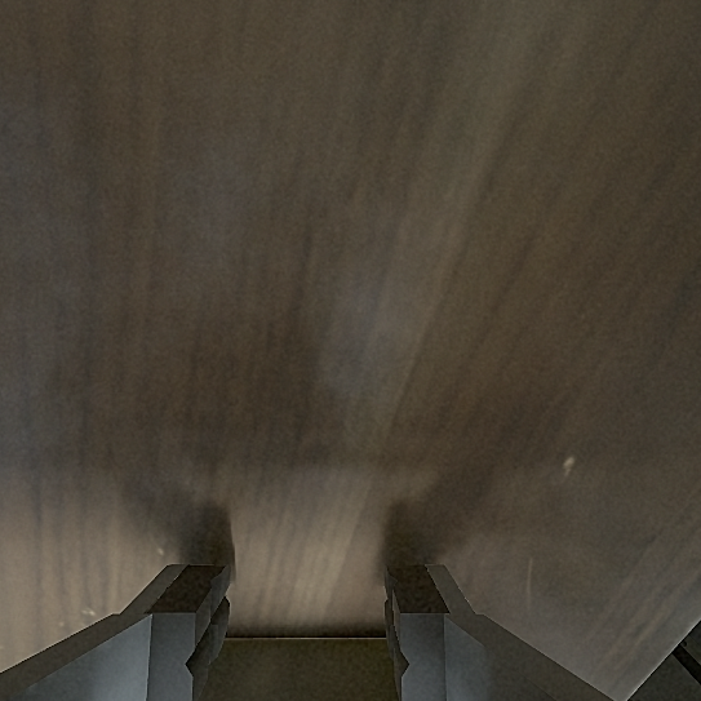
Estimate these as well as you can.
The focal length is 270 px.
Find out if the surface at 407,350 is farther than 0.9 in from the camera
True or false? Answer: True
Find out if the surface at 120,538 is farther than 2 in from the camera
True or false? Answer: True
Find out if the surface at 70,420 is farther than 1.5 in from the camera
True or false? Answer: True
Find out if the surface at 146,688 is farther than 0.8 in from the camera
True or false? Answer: True
